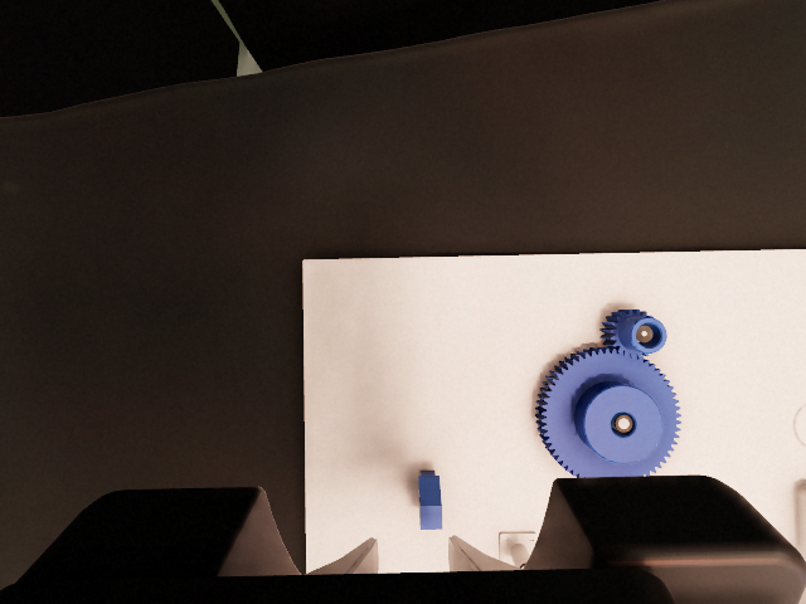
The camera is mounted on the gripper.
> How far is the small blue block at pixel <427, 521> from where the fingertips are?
2.6 cm
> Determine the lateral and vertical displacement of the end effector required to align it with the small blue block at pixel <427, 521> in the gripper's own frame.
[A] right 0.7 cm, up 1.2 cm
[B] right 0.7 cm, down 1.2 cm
[B] right 0.7 cm, down 1.2 cm
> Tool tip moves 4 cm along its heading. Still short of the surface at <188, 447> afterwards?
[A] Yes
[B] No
[A] Yes
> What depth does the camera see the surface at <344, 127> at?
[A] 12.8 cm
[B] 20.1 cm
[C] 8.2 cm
[B] 20.1 cm
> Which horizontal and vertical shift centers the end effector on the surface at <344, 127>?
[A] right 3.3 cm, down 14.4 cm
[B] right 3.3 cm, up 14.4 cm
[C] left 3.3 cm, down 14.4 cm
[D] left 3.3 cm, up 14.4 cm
[D] left 3.3 cm, up 14.4 cm
